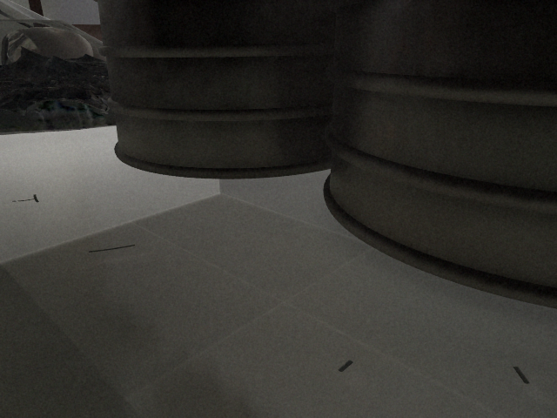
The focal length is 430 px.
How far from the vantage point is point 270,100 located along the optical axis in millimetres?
186

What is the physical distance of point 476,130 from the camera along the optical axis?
9.7 centimetres

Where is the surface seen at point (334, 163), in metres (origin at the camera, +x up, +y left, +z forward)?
(0.016, -0.020, 0.154)

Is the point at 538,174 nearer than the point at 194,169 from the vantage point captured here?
Yes

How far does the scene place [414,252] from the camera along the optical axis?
116mm

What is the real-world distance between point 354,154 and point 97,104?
25.4 cm

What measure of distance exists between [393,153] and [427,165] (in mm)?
11

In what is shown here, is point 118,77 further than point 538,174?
Yes

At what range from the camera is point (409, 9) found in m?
0.10

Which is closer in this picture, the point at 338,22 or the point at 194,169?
the point at 338,22

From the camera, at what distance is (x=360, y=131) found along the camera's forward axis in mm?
127

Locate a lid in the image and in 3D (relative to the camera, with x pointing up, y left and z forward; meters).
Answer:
(251,78), at (0.055, 0.011, 0.181)

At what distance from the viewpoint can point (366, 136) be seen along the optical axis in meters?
0.12

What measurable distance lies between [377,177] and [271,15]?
0.09 m

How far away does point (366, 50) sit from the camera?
0.12 m

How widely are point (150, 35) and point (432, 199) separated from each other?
13.9 cm

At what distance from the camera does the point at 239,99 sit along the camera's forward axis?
18.4cm

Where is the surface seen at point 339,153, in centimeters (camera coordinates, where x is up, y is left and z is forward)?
(1.8, -2.0, 13.7)
